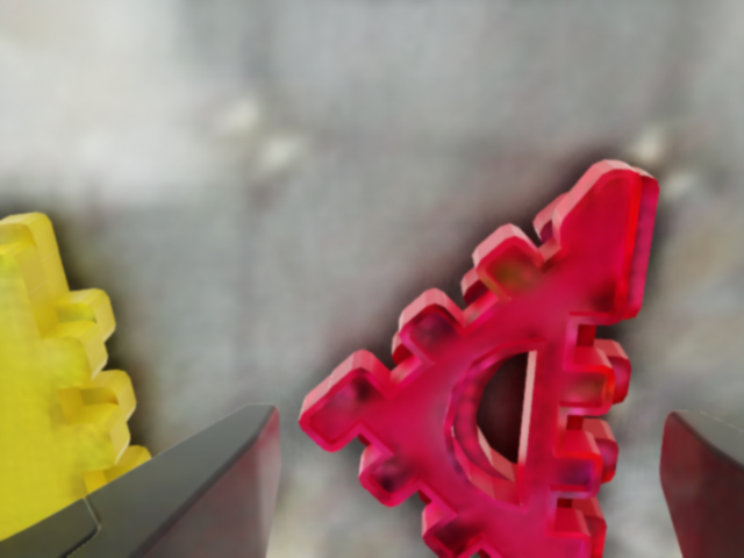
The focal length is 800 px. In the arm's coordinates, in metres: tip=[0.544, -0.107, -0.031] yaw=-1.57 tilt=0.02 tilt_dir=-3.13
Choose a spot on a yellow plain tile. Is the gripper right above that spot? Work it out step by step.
Yellow plain tile: pixel (36, 227)
Going straight down, the gripper lands at: (463, 405)
Gap right in the image ~ -0.062 m
Gap up in the image ~ 0.027 m
Image right, in the arm's axes = (cos(yaw), sin(yaw)) = (cos(-1.57), sin(-1.57)) = (0.001, -1.000)
Image up, in the arm's axes = (-sin(yaw), cos(yaw)) = (1.000, 0.001)
Move = gap right * image right + gap up * image up = -0.062 * (0.001, -1.000) + 0.027 * (1.000, 0.001) = (0.027, 0.062) m
New position = tip + move = (0.544, -0.107) + (0.027, 0.062) = (0.571, -0.045) m
Length of the move = sqrt(0.027**2 + 0.062**2) = 0.068 m
Lined up (within 0.02 m)? 0.068 >= 0.02, so no
